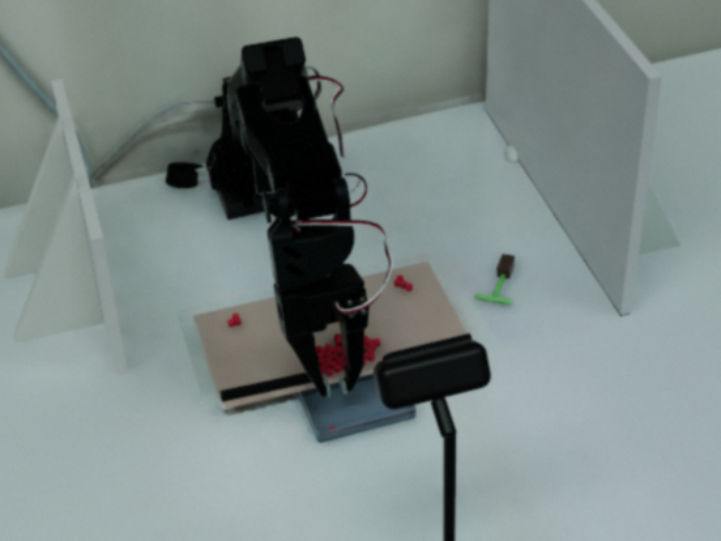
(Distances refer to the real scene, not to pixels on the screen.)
How far would I have to move to get from point (98, 79) to point (530, 284) in a straight line? about 0.5 m
What's the camera depth reading for the pale blue cable near (37, 90)? about 1.3 m
Looking at this photo, what's the depth of point (648, 79)? about 1.1 m
